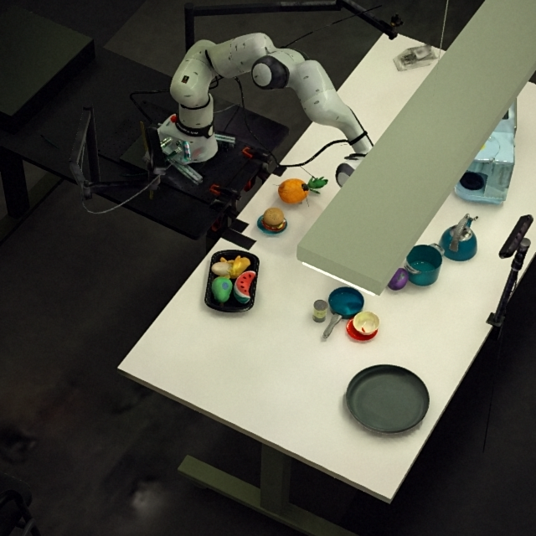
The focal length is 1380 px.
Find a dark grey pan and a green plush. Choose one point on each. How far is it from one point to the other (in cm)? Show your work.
Dark grey pan: at (368, 398), depth ~ 408.0 cm
Green plush: at (224, 290), depth ~ 427.8 cm
Gap in the image plane ~ 53.5 cm
Depth gap = 427.8 - 408.0 = 19.8 cm
Straight-line distance = sqrt(gap in the image plane**2 + depth gap**2) = sqrt(53.5**2 + 19.8**2) = 57.0 cm
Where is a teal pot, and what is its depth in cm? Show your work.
Pixel: (428, 260)
Edges: (417, 285), (427, 245)
Size in the image = sqrt((427 - 417)**2 + (285 - 245)**2) = 41 px
True size ~ 13.4 cm
Distance = focal length * true size / size in the image = 1380 * 13.4 / 41 = 451.0 cm
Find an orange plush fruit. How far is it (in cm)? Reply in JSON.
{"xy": [291, 188], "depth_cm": 453.6}
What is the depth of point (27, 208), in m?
5.478
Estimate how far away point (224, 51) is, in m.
4.232
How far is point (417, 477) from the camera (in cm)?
480.7
